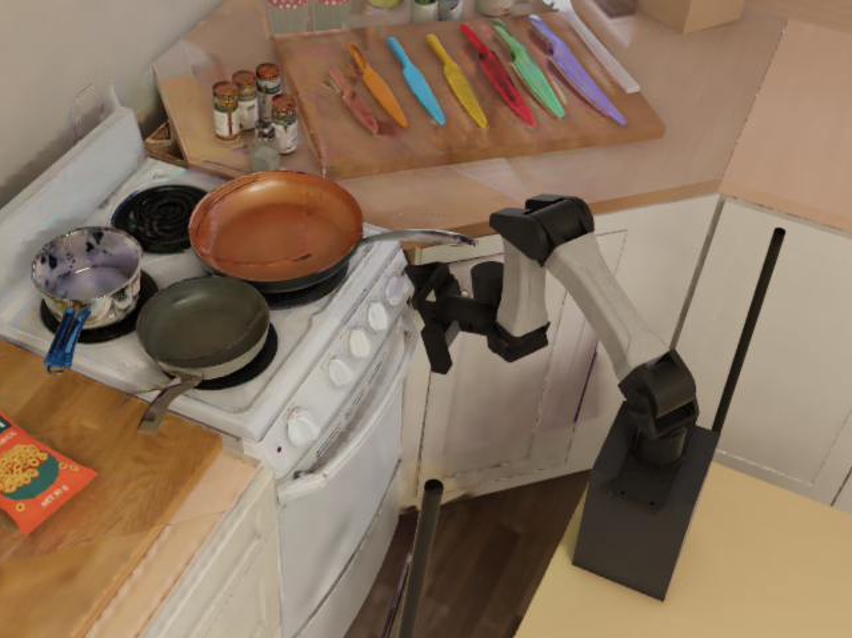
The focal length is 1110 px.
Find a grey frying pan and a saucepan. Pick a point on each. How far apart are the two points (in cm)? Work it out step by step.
Grey frying pan: pixel (188, 328), depth: about 175.9 cm
Saucepan: pixel (88, 257), depth: about 184.8 cm
Gap across the image: about 21.5 cm
Depth gap = 184.8 - 175.9 = 8.9 cm
Total distance = sqrt(gap across the image^2 + depth gap^2) = sqrt(21.5^2 + 8.9^2) = 23.3 cm
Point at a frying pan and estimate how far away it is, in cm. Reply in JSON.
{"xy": [294, 227], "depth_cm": 193.8}
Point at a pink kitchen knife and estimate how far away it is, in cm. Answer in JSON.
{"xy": [367, 117], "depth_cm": 215.0}
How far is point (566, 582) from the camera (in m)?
1.636
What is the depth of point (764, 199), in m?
2.107
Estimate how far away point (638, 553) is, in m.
1.570
